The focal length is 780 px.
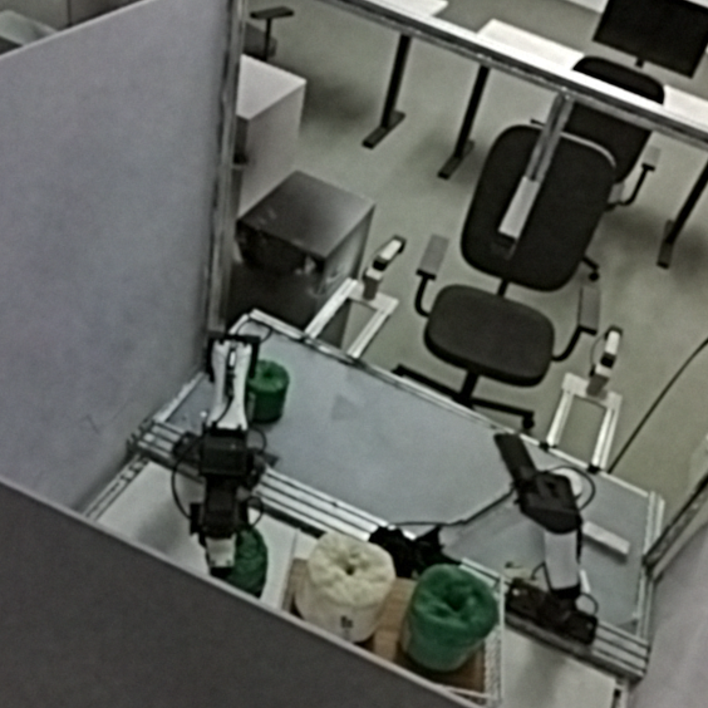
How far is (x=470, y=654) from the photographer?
1013 mm

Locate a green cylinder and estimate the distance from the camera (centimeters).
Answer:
(436,619), 94.6 centimeters

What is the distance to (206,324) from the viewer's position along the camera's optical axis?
1.883m

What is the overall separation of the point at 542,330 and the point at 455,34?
175.5cm

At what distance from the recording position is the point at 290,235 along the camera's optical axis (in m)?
2.539

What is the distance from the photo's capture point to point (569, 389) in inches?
87.10

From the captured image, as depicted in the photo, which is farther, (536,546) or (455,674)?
(536,546)

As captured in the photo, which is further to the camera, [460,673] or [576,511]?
[576,511]

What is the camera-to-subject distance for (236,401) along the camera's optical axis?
50.45 inches

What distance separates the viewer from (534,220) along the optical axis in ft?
9.329

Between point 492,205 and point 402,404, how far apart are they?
3.688 feet

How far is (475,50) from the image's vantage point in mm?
1327

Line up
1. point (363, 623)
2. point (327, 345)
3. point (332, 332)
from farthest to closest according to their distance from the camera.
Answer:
point (332, 332)
point (327, 345)
point (363, 623)

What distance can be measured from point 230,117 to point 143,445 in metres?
0.719

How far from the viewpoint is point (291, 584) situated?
3.540ft

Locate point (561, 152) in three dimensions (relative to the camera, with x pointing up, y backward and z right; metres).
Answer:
(0.684, -2.718, 0.721)

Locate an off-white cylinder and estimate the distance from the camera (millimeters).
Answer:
[347,583], 964 millimeters

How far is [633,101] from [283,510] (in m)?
1.040

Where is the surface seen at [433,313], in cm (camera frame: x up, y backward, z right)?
(14.3, -286.7, 30.0)
